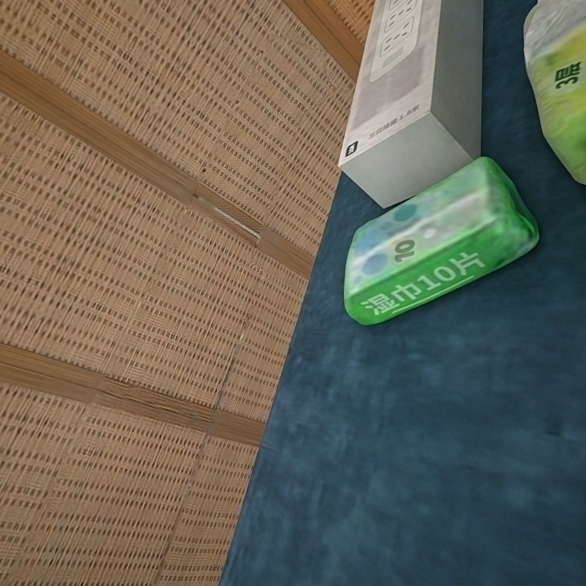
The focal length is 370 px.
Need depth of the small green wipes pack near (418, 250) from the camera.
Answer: about 22.2 cm
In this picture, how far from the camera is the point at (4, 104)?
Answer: about 68.9 cm
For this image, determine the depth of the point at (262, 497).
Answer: about 27.7 cm
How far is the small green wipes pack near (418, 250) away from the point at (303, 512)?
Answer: about 18.4 cm
